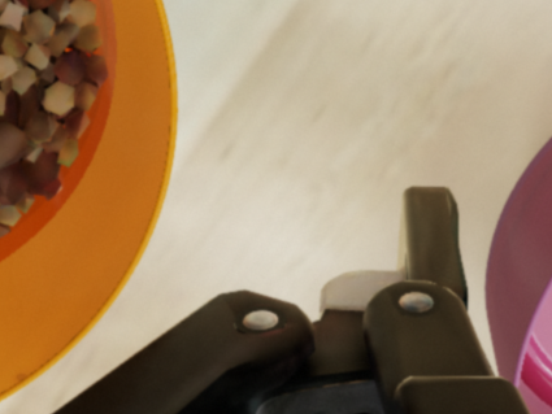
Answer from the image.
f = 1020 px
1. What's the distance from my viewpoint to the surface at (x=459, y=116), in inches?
8.5 inches
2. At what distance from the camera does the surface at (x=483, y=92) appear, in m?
0.214 metres
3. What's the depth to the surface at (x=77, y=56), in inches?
7.1 inches
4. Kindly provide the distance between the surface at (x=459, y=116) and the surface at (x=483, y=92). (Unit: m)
0.007 metres
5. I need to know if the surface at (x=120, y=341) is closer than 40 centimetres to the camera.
Yes
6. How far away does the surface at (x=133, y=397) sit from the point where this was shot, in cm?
10.2 centimetres
